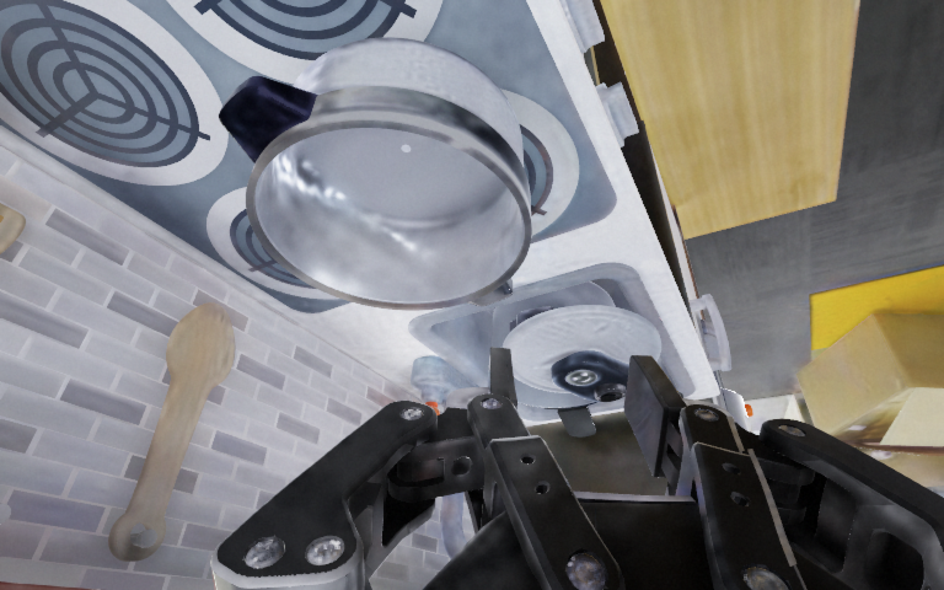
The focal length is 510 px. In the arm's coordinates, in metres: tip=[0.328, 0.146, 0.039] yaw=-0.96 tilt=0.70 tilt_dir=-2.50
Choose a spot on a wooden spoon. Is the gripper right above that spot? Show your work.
Wooden spoon: at (203, 360)
Where the gripper would land: (544, 123)
Error right in the image: about -0.205 m
Error up in the image: about -0.136 m
Image right, in the arm's axes = (cos(yaw), sin(yaw)) = (cos(-0.96), sin(-0.96)) = (0.574, -0.819)
Image up, in the arm's axes = (-sin(yaw), cos(yaw)) = (0.819, 0.574)
Move = error right * image right + error up * image up = -0.205 * (0.574, -0.819) + (-0.136) * (0.819, 0.574) = (-0.229, 0.090) m
New position = tip + move = (0.328, 0.146) + (-0.229, 0.090) = (0.099, 0.236) m
Distance to move = sqrt((-0.229)^2 + 0.090^2) = 0.246 m
Lined up (within 0.02 m)? 0.246 >= 0.02, so no
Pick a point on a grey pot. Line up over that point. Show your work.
Grey pot: at (380, 193)
Where the gripper would land: (544, 123)
Error right in the image: about -0.087 m
Error up in the image: about -0.047 m
Image right, in the arm's axes = (cos(yaw), sin(yaw)) = (cos(-0.96), sin(-0.96)) = (0.574, -0.819)
Image up, in the arm's axes = (-sin(yaw), cos(yaw)) = (0.819, 0.574)
Move = error right * image right + error up * image up = -0.087 * (0.574, -0.819) + (-0.047) * (0.819, 0.574) = (-0.088, 0.044) m
New position = tip + move = (0.328, 0.146) + (-0.088, 0.044) = (0.240, 0.190) m
Distance to move = sqrt((-0.088)^2 + 0.044^2) = 0.098 m
Lined up to begin with (within 0.02 m)? 0.098 >= 0.02, so no
